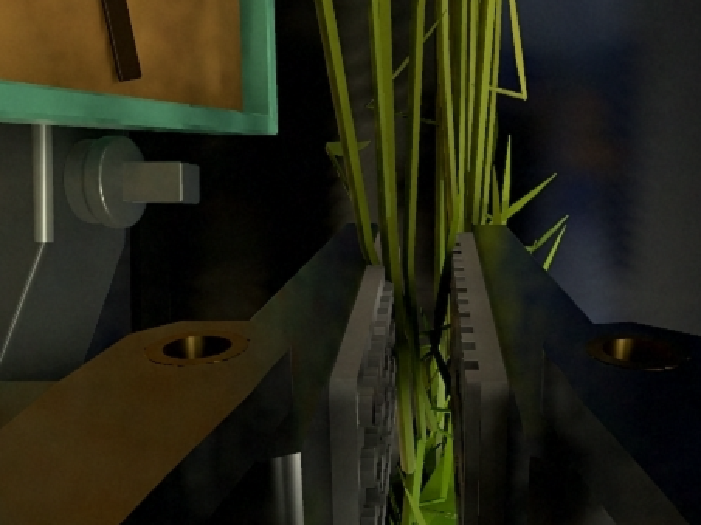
Query: is point (669,343) further away than 9 centimetres from cam
True or false?
Result: False
Query: Depth of point (109,265) minus depth of point (464,237)? Don't use digits.
Result: Seven centimetres
Query: Find the distance between point (113,75) and the camera. Don't use digits.
Result: Fifteen centimetres
Query: Need to know the nearer one: point (79,370) or point (81,93).
Result: Point (79,370)
Query: the depth at point (484,24)? Don't use digits.
Result: Nine centimetres
